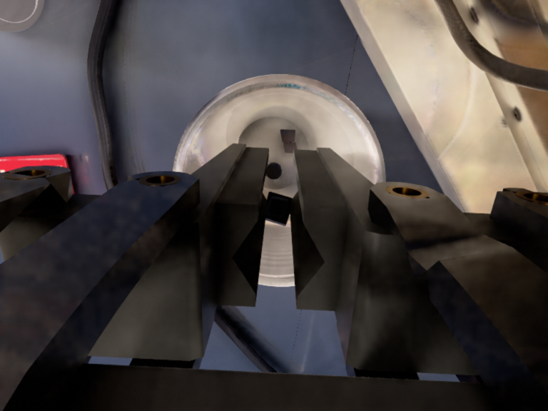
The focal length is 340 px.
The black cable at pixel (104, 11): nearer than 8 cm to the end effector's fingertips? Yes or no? no
